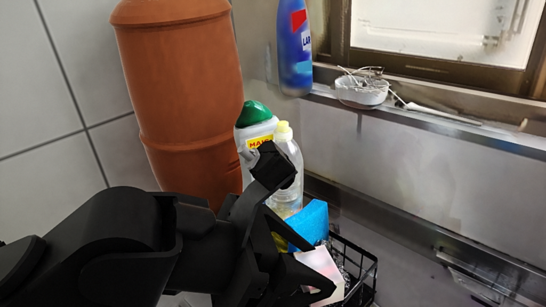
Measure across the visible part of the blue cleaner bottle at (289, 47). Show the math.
True size: about 6.3 cm
Endpoints: (276, 48), (311, 47)
Size in the image = sqrt((311 - 276)^2 + (48 - 47)^2) = 35 px
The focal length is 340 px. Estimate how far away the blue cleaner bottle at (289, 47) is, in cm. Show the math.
Distance = focal length * true size / size in the image = 340 * 6.3 / 35 = 61.2 cm
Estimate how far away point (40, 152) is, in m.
0.551
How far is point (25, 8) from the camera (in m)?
0.482
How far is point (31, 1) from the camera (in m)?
0.485
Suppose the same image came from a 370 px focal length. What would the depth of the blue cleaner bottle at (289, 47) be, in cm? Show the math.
Distance = focal length * true size / size in the image = 370 * 6.3 / 35 = 66.6 cm
